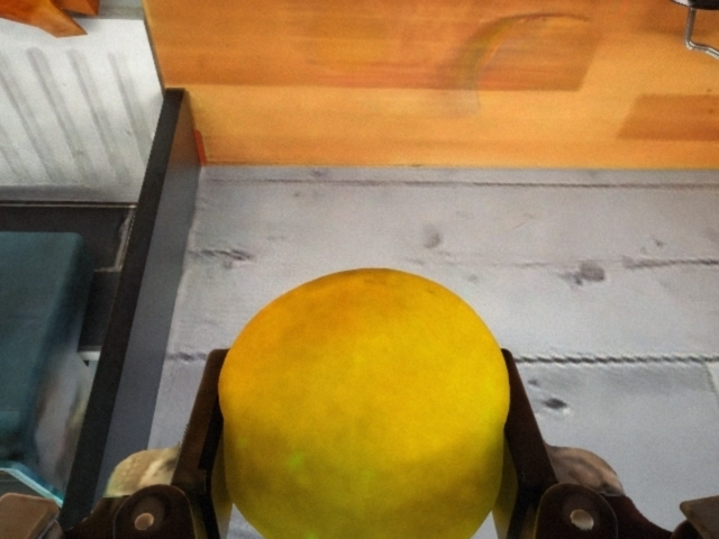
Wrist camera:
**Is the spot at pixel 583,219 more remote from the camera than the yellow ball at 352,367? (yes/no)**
yes

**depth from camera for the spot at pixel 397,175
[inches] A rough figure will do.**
12 inches.

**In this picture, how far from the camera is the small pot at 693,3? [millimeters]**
Approximately 218 millimeters.

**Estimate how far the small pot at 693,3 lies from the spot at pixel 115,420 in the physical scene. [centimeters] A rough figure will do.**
It comes to 26 centimeters.

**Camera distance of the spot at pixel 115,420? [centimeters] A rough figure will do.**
Its depth is about 19 centimeters.

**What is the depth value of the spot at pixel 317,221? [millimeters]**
It's 294 millimeters away.

